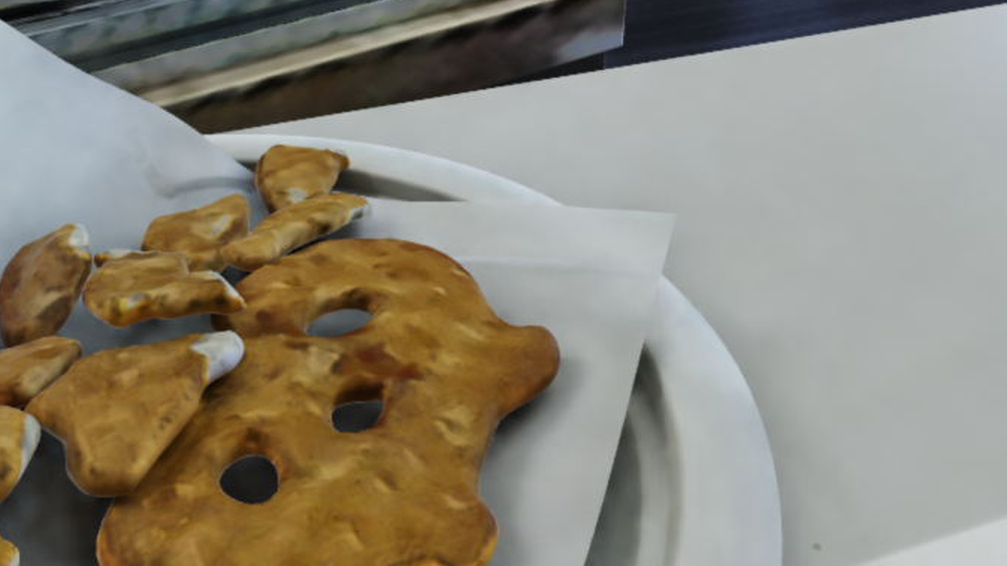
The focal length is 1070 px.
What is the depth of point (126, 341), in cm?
14.5
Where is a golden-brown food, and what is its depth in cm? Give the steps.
Pixel: (157, 293)
Edges: (82, 292), (220, 275)
Size in the image = sqrt((220 - 82)^2 + (292 - 275)^2) = 139 px
True size: about 1.7 cm
Depth = focal length * true size / size in the image = 1070 * 1.7 / 139 = 13.1 cm
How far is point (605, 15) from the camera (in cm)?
62.6
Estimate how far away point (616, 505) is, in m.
0.125
